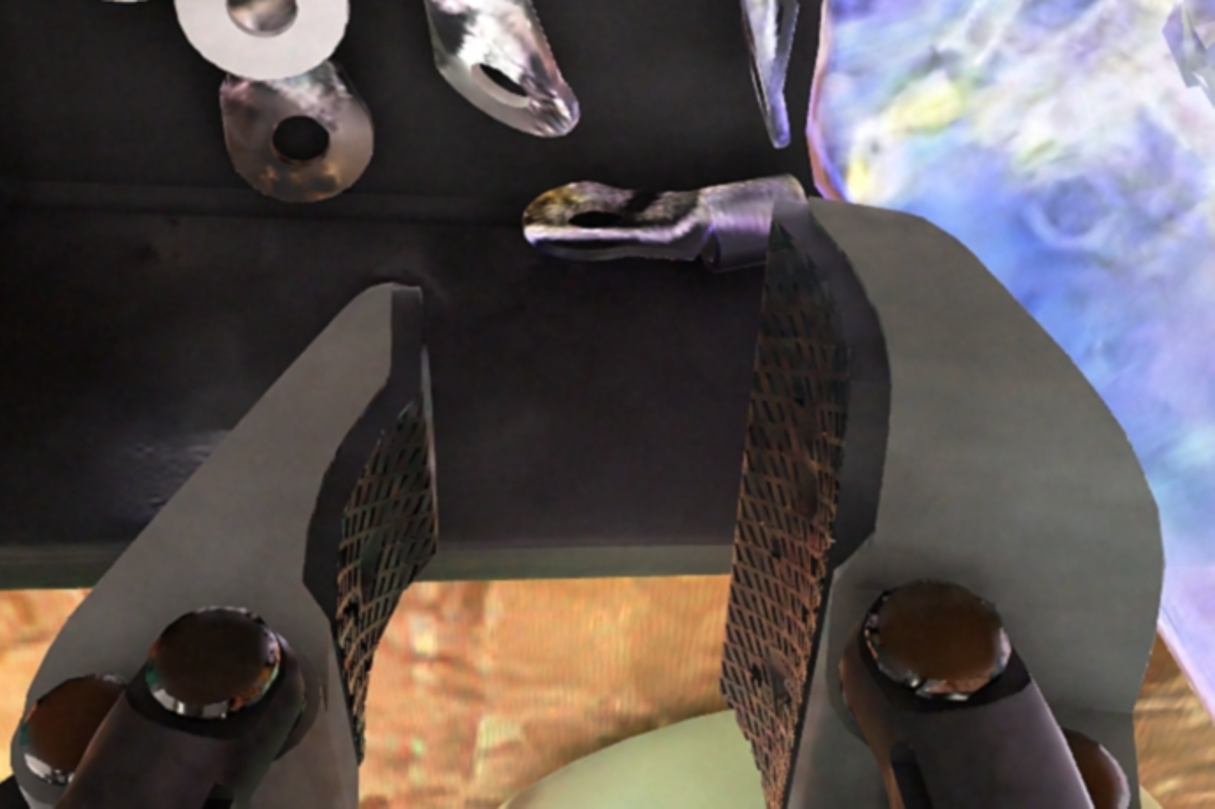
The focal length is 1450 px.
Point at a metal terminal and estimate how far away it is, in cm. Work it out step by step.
Pixel: (250, 159)
Edges: (227, 144), (372, 120)
Apparent span = √((372 − 227)² + (144 − 120)²) = 147 px
Actual span ≈ 2.2 cm
Distance = focal length × actual span ÷ apparent span = 1450 × 2.2 ÷ 147 = 21.7 cm
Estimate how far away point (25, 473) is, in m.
0.198
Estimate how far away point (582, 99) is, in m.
0.219
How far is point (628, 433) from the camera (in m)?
0.209
